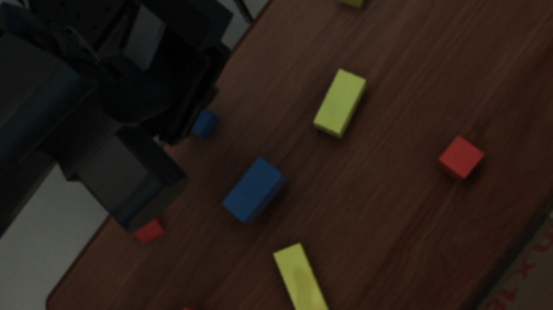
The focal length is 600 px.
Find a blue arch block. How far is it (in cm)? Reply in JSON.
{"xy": [237, 205], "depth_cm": 57.8}
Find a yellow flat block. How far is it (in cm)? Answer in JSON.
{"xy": [296, 263], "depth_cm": 59.9}
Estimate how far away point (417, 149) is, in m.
0.600
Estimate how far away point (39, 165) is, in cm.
68.2
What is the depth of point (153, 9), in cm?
41.2
